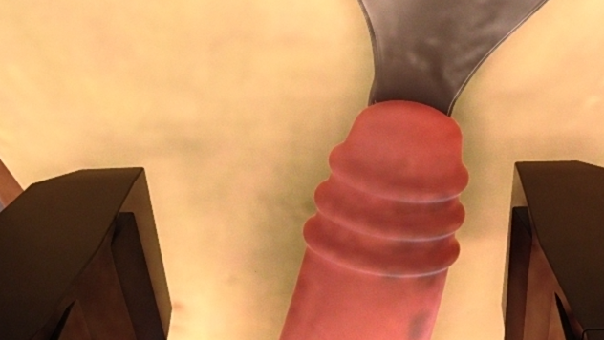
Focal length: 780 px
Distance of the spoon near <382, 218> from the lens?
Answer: Approximately 89 mm.
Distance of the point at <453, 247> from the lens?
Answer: Approximately 95 mm.
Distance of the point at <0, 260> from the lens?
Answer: Approximately 74 mm.
